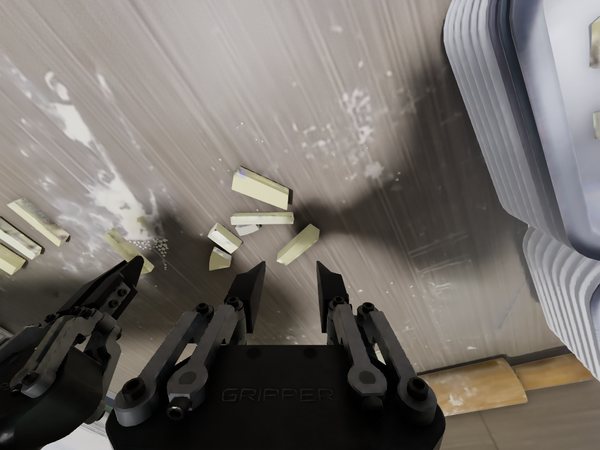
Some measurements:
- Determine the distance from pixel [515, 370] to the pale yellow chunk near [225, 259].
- 15.3 in
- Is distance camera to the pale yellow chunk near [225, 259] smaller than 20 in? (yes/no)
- yes
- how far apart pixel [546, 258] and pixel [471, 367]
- 9.5 in
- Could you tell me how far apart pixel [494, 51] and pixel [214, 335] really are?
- 6.5 in
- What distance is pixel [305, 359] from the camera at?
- 3.5 in
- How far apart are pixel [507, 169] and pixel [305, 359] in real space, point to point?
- 6.3 in
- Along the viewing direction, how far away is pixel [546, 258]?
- 7.5 in
